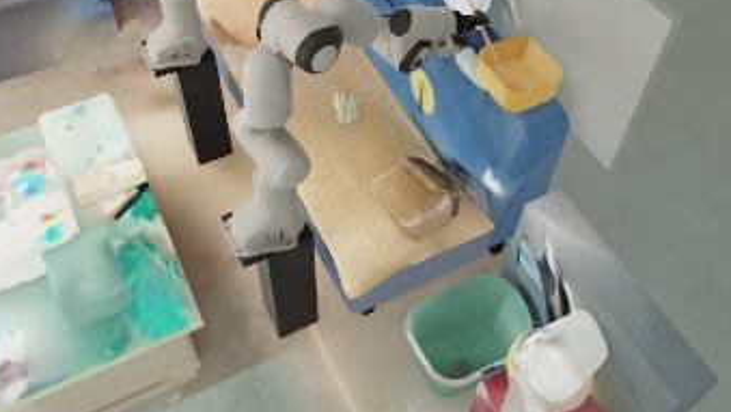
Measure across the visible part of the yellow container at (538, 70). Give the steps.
Real size ≈ 22.1 cm
Opposite edges: (493, 43), (543, 101)
Size in pixels = √((543 − 493)² + (101 − 43)²) = 77 px
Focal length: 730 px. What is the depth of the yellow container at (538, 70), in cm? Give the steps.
Distance = focal length × real size / size in pixels = 730 × 22.1 / 77 = 209.5 cm
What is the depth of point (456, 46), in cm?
187.6
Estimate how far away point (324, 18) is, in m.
1.57
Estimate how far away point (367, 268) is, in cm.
212.2
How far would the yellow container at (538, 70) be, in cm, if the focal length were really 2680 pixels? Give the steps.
Distance = focal length × real size / size in pixels = 2680 × 22.1 / 77 = 769.2 cm
